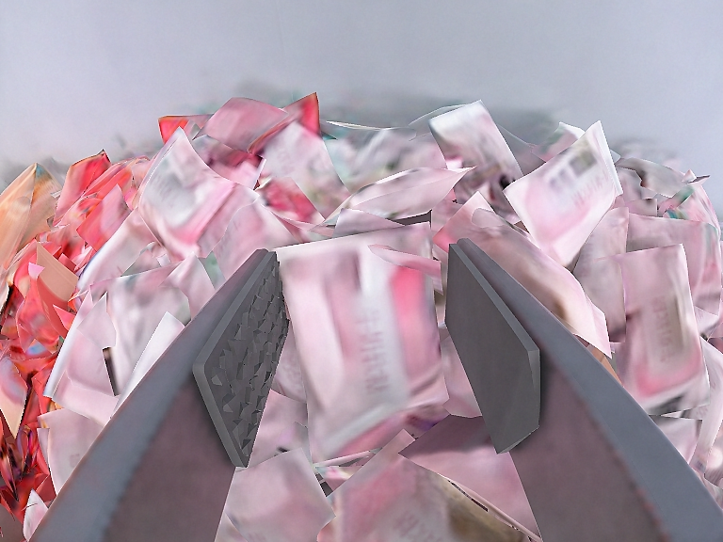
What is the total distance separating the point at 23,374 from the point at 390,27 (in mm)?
289

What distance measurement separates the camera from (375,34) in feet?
0.52

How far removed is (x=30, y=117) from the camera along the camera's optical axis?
0.683 feet

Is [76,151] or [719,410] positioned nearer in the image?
[719,410]

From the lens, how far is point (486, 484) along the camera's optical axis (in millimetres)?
65

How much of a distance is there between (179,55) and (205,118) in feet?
0.24

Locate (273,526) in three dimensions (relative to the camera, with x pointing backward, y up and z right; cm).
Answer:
(-7.4, -7.1, -2.5)

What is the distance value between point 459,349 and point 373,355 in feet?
0.08

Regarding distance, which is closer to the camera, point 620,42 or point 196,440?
point 196,440

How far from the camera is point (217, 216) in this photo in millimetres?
116

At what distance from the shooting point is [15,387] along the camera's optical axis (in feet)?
0.35

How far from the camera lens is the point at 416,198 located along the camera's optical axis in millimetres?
108

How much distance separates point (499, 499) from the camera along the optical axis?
6.2 centimetres

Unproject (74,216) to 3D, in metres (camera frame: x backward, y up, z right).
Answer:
(-0.160, 0.034, -0.182)

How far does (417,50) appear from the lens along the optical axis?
0.16 meters

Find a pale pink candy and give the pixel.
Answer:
[361,348]

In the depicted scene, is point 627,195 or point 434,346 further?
point 627,195

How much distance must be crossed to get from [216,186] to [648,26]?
0.24m
